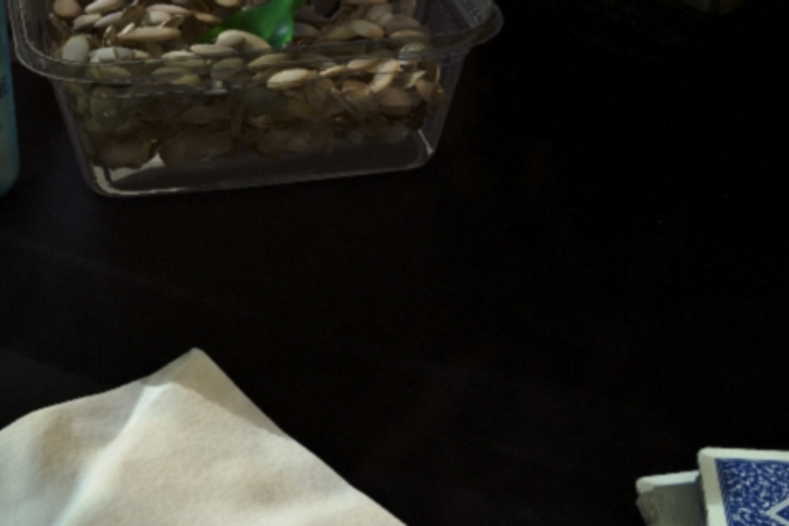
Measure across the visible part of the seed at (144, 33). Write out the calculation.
Actual size ≈ 2.4 cm
Endpoints: (119, 33), (181, 33)
Apparent size = 181 - 119 = 62 px
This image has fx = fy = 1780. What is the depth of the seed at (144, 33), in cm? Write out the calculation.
Depth = focal length × actual size / apparent size = 1780 × 2.4 / 62 = 68.9 cm
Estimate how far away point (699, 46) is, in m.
0.769
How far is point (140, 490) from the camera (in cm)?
53.4
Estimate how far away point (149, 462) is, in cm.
54.6
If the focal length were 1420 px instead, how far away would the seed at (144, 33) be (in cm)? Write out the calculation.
Depth = focal length × actual size / apparent size = 1420 × 2.4 / 62 = 55.0 cm
